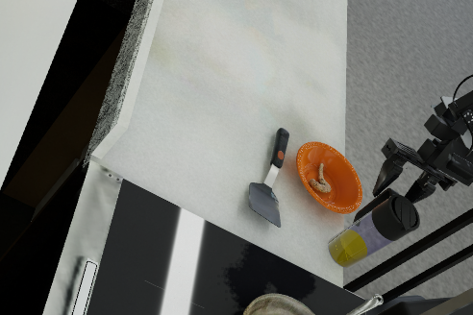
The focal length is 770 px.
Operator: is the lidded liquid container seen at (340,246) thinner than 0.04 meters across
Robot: no
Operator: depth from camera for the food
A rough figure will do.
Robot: around 1.6 meters
